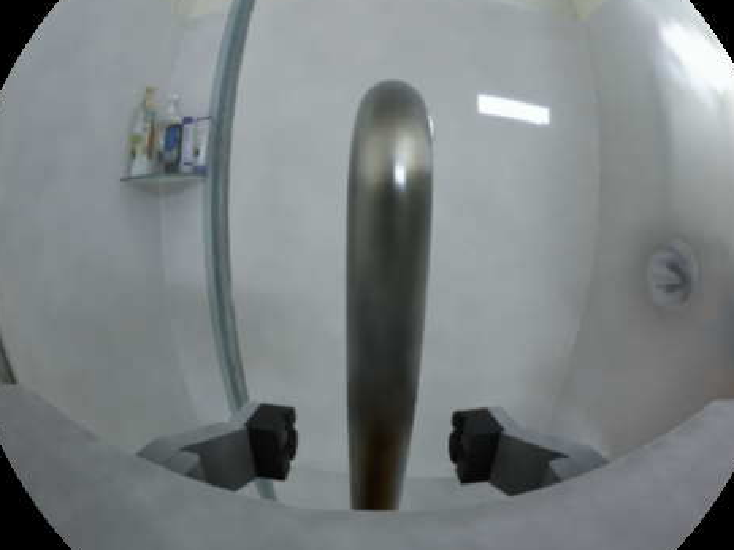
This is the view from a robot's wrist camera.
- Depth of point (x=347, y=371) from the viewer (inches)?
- 2.5 inches
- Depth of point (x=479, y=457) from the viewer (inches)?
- 2.4 inches
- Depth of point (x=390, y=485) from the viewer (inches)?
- 2.7 inches
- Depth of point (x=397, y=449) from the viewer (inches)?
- 2.6 inches
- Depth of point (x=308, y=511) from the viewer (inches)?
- 1.1 inches
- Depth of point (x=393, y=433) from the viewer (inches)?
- 2.5 inches
